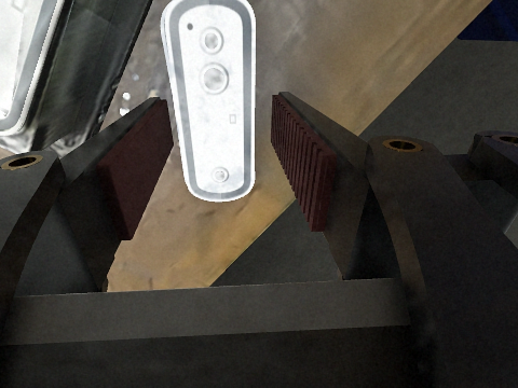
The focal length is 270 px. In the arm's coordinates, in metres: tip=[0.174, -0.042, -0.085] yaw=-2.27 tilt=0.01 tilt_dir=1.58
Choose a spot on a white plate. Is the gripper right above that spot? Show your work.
White plate: at (203, 128)
Spot straight below the gripper: (221, 115)
Offset right in the picture ≈ -0.009 m
Offset up in the picture ≈ -0.006 m
Picture right, in the arm's axes = (cos(yaw), sin(yaw)) = (cos(-2.27), sin(-2.27)) = (-0.644, -0.765)
Picture up, in the arm's axes = (-sin(yaw), cos(yaw)) = (0.765, -0.644)
Move = offset right × picture right + offset up × picture up = -0.009 × (-0.644, -0.765) + (-0.006) × (0.765, -0.644) = (0.001, 0.011) m
Target = tip + move = (0.174, -0.042) + (0.001, 0.011) = (0.175, -0.031) m
Length of the move = √(0.001² + 0.011²) = 0.011 m
Lined up (within 0.02 m)? 0.011 < 0.02, so yes
